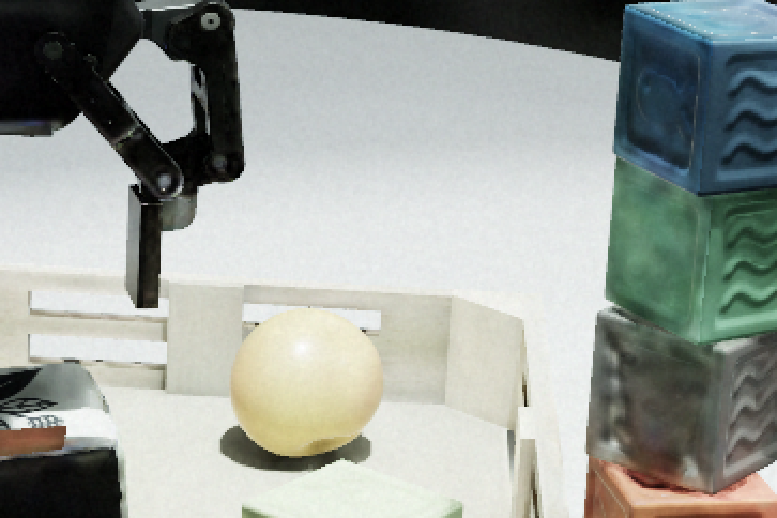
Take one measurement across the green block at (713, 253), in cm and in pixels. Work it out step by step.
Real span ≈ 5.1 cm
Endpoints: (703, 344), (720, 195)
Span in the image = sqrt((720 - 703)^2 + (344 - 195)^2) = 150 px
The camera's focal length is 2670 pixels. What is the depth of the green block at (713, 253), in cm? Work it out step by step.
Distance = focal length * real span / span in the image = 2670 * 5.1 / 150 = 90.8 cm
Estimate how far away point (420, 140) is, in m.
1.500
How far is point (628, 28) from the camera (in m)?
0.889
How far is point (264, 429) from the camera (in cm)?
102.1
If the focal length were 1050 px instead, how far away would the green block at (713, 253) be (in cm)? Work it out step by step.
Distance = focal length * real span / span in the image = 1050 * 5.1 / 150 = 35.7 cm
